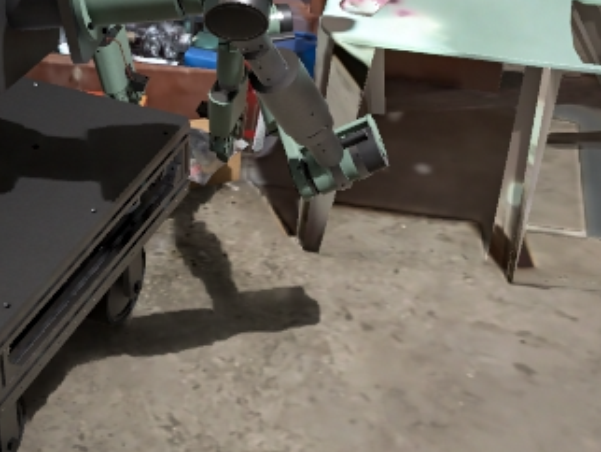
point-to-point distance the pink rag at (x=372, y=2)–the lumpy grey metal component at (x=167, y=45) = 2.2 feet
distance from the surface at (x=53, y=68) to the surface at (x=394, y=45) = 2.7 feet
greater camera distance (the lumpy grey metal component at (x=167, y=45), the pink rag at (x=372, y=2)) = The lumpy grey metal component
